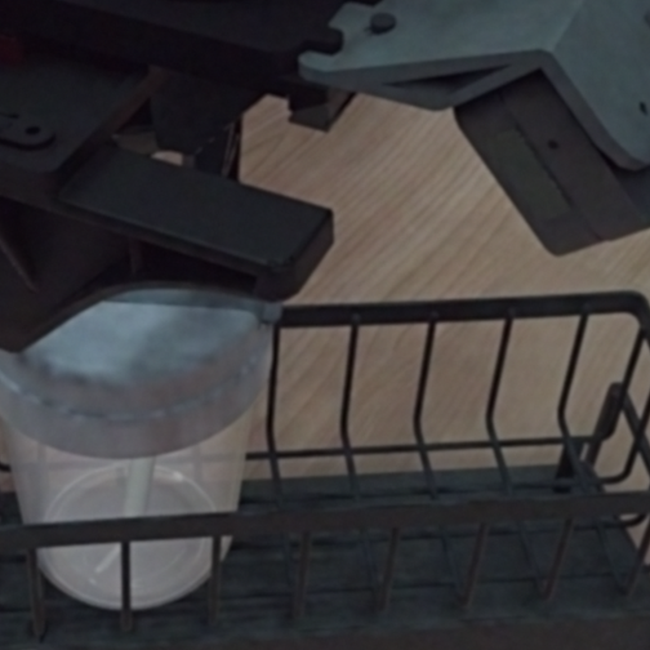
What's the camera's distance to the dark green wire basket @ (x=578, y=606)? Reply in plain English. I'd estimate 0.473 meters.
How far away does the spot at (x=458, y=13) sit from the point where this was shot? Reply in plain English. Depth: 0.272 meters.
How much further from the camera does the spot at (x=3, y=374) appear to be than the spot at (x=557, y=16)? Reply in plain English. It's 0.122 meters farther away.
